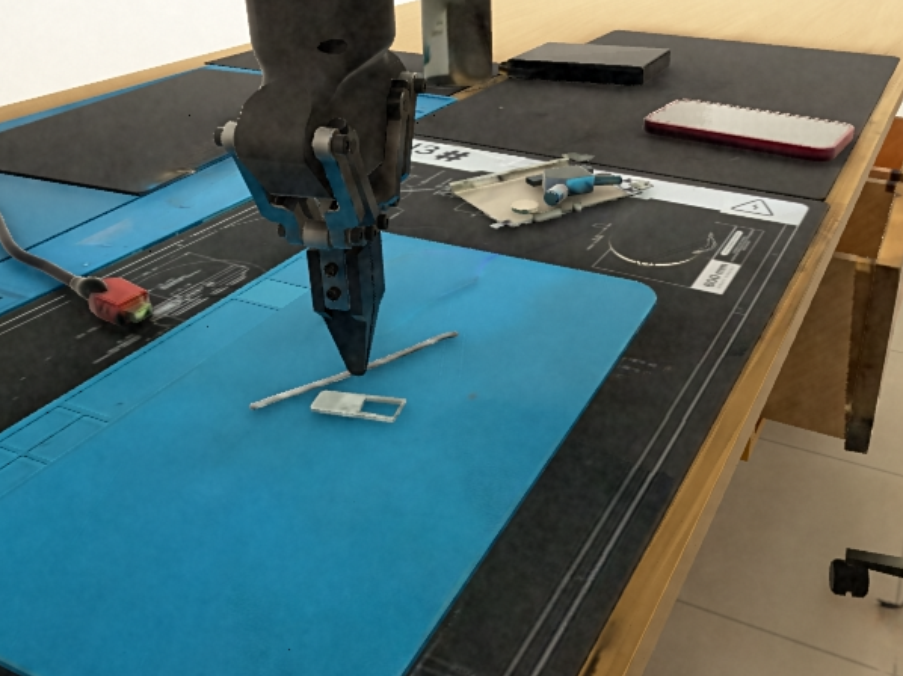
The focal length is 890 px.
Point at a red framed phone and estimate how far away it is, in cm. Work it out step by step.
Location: (752, 129)
Edge pixels: (651, 114), (847, 144)
Apparent size = sqrt((847 - 651)^2 + (144 - 114)^2) = 198 px
Actual size ≈ 15.4 cm
Distance = focal length * actual size / apparent size = 890 * 15.4 / 198 = 69.2 cm
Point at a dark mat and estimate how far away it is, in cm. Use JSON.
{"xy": [100, 142], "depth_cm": 67.6}
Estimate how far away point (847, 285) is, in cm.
67.3
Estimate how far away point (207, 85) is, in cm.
83.6
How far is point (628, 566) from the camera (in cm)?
28.9
